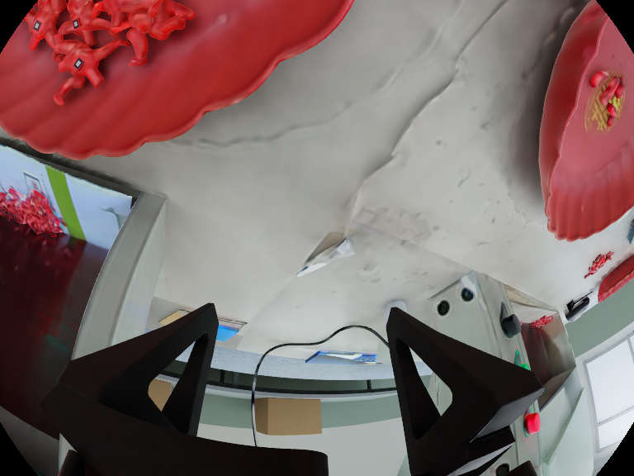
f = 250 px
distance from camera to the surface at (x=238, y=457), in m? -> 0.031
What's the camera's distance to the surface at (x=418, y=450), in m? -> 0.067
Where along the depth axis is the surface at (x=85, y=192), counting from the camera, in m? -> 0.137
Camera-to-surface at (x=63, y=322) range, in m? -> 0.136
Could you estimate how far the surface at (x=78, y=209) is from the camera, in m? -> 0.150
